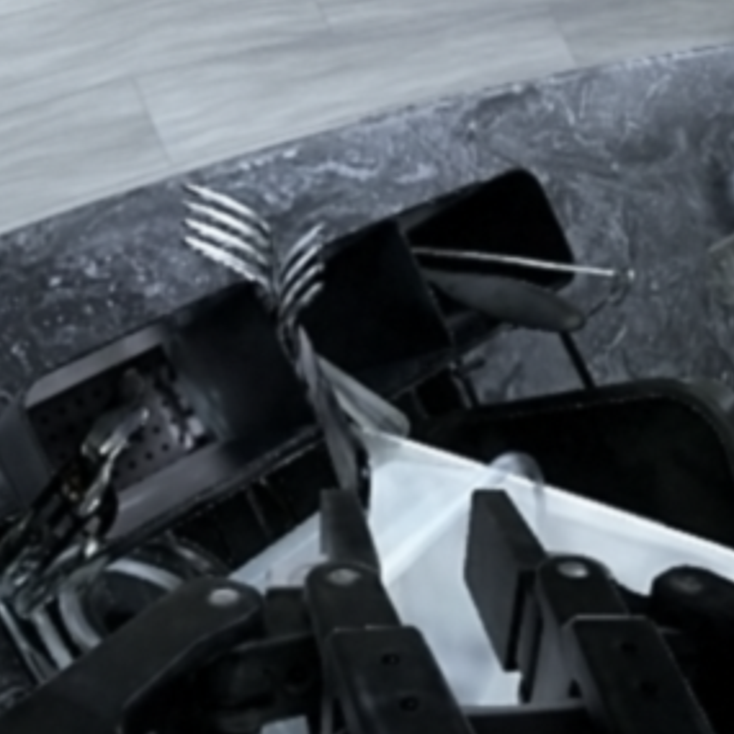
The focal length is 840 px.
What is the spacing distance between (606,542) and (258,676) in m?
0.241

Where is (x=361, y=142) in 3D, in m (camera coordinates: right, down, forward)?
(-0.001, -0.145, 0.534)

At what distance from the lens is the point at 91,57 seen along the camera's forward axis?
4.395 ft

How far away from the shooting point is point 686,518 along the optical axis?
378 millimetres

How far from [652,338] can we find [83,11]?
115.7cm

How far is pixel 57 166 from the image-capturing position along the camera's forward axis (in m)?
1.281

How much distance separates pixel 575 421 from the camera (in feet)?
1.340

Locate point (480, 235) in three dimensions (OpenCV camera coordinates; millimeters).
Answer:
(59, -67, 425)

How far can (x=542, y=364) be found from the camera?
597mm

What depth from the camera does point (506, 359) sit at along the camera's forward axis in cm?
57.7

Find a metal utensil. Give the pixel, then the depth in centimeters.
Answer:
[359,467], 20.4 centimeters

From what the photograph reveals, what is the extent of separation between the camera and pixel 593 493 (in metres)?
0.416

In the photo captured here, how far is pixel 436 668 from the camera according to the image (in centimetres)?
9.4
